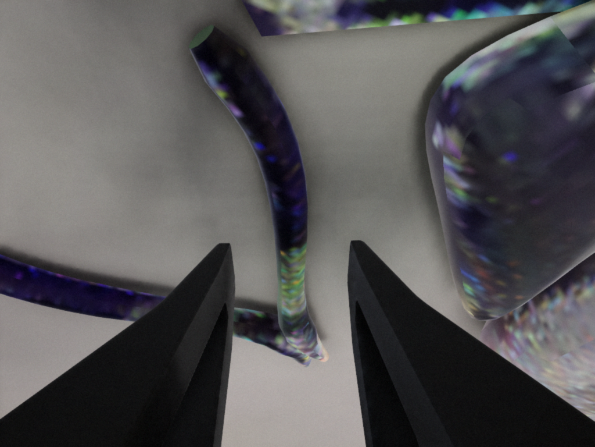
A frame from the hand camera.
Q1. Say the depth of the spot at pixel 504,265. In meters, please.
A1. Roughly 0.120 meters.

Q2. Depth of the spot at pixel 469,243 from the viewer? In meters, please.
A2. Roughly 0.121 meters.

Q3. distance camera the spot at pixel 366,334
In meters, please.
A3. Roughly 0.104 meters.

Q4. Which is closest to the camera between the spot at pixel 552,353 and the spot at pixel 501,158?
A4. The spot at pixel 501,158.

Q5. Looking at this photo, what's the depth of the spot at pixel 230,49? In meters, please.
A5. Roughly 0.092 meters.

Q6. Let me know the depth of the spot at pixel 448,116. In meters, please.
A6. Roughly 0.098 meters.

